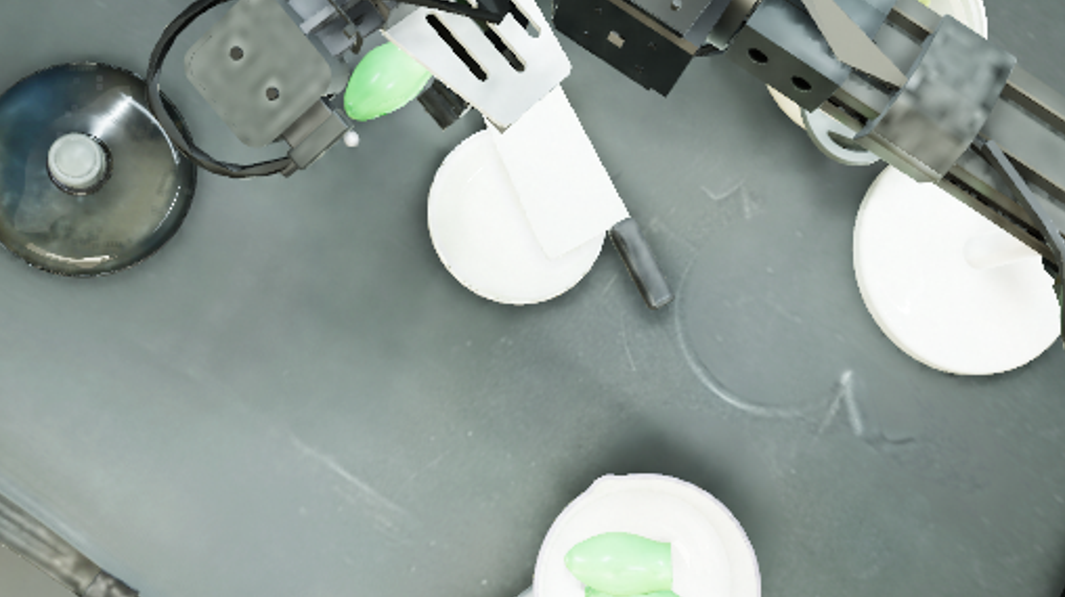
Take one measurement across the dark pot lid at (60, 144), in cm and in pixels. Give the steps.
Real span ≈ 11.2 cm
Endpoints: (22, 79), (132, 266)
Span in the image = √((132 − 22)² + (266 − 79)²) = 217 px
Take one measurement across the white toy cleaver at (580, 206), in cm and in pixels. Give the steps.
Real span ≈ 5.2 cm
Endpoints: (534, 231), (615, 188)
Span in the image = √((615 − 534)² + (231 − 188)²) = 92 px
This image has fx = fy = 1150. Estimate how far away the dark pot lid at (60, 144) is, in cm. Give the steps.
Depth = focal length × real span ÷ span in the image = 1150 × 11.2 ÷ 217 = 59.4 cm
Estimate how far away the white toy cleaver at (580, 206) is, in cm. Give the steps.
Depth = focal length × real span ÷ span in the image = 1150 × 5.2 ÷ 92 = 65.0 cm
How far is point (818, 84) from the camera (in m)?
0.361
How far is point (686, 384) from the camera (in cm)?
64.5
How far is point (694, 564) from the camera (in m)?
0.625
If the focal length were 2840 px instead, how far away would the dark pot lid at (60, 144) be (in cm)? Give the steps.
Depth = focal length × real span ÷ span in the image = 2840 × 11.2 ÷ 217 = 146.6 cm
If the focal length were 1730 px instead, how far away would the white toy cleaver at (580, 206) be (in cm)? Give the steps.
Depth = focal length × real span ÷ span in the image = 1730 × 5.2 ÷ 92 = 97.8 cm
